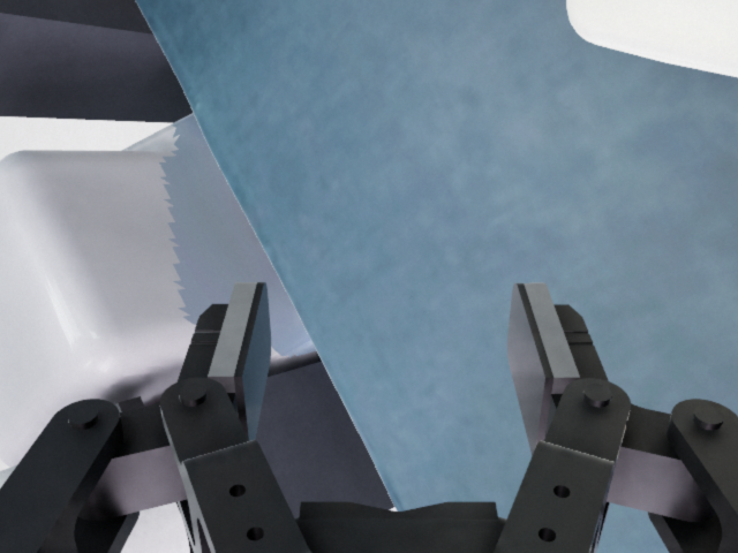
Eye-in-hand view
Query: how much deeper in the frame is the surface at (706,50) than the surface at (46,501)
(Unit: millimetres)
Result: 107
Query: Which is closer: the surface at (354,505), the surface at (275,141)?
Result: surface at (354,505)
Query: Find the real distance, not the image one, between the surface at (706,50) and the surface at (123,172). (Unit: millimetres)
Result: 545
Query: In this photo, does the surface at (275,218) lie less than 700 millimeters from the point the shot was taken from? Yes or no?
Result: yes
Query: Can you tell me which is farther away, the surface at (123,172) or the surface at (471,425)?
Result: surface at (123,172)
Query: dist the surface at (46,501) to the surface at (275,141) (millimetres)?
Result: 371
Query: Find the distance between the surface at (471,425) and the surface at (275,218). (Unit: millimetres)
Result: 170
